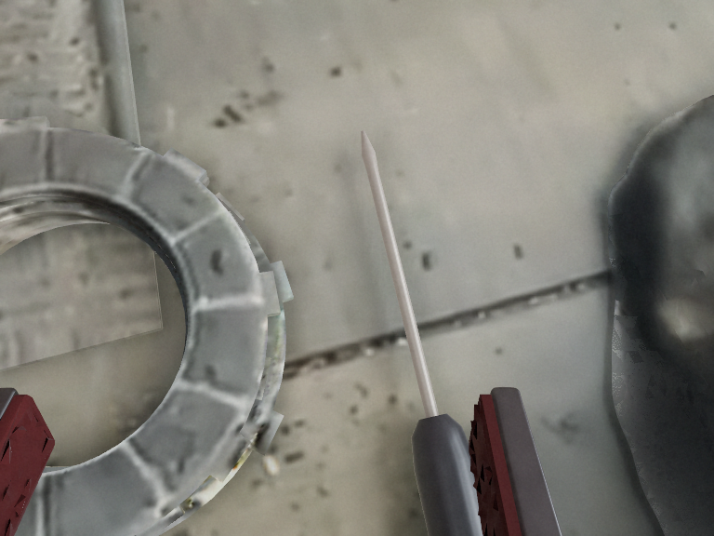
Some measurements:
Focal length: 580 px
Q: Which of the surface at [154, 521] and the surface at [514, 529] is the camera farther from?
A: The surface at [154, 521].
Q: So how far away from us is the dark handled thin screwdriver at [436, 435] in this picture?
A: 14.9 cm.
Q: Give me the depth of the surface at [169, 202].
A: 15.5 cm.
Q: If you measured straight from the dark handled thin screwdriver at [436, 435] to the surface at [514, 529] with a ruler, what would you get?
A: 5.8 cm.
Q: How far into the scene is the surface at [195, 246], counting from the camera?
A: 15.3 cm.
